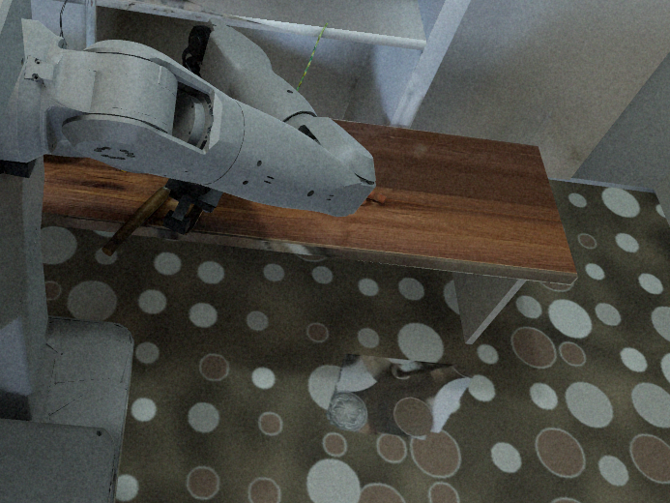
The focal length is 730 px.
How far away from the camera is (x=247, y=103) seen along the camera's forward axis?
120.3cm

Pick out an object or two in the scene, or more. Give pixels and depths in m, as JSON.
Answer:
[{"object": "hammer", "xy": [132, 224], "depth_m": 1.359}]

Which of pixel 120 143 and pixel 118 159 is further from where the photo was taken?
pixel 118 159

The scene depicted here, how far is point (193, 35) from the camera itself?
1333mm

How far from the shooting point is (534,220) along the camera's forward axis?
1.673 metres

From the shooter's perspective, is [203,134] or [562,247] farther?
[562,247]

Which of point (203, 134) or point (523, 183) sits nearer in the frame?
point (203, 134)

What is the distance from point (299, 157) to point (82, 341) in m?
0.798

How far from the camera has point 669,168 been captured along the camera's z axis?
254.7 cm

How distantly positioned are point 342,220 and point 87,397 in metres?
0.631

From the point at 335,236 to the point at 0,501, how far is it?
78.3 cm

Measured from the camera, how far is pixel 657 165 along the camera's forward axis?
2532 millimetres

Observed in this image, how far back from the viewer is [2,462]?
1.112 meters

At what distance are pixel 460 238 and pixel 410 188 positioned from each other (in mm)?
155

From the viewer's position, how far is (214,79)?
1.283 meters

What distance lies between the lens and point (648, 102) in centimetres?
229.4

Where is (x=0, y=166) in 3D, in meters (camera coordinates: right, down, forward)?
(-0.378, -0.095, 0.783)

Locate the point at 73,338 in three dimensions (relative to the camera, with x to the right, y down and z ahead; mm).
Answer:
(-547, 183, 1488)
